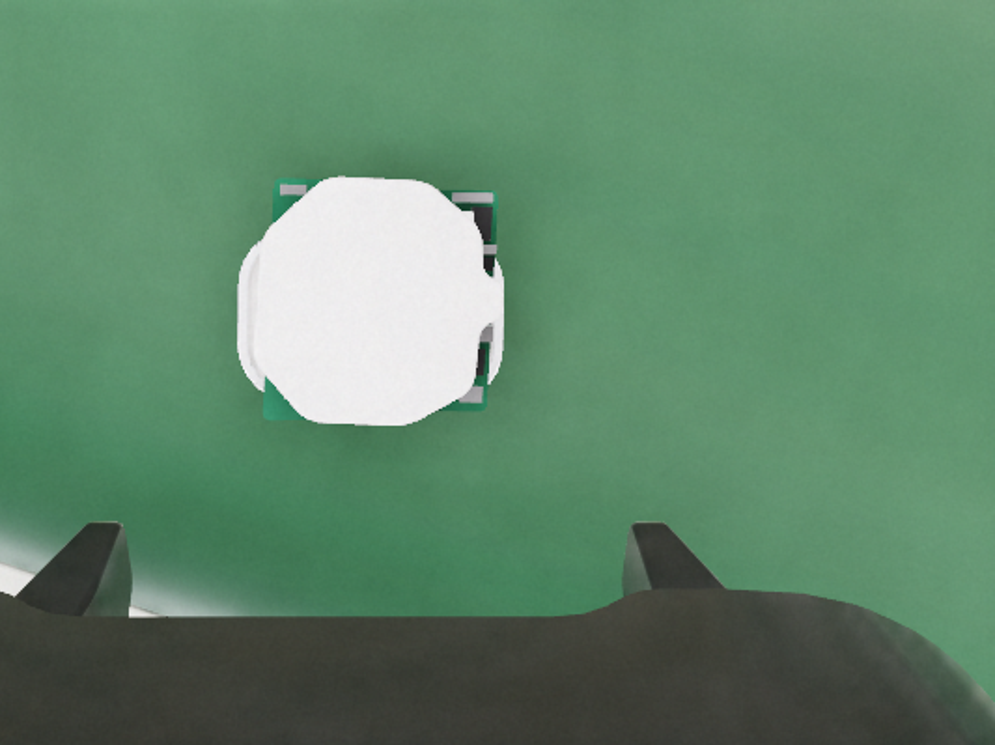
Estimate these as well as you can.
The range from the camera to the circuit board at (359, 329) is 192 mm.
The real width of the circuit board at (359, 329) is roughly 37 mm.
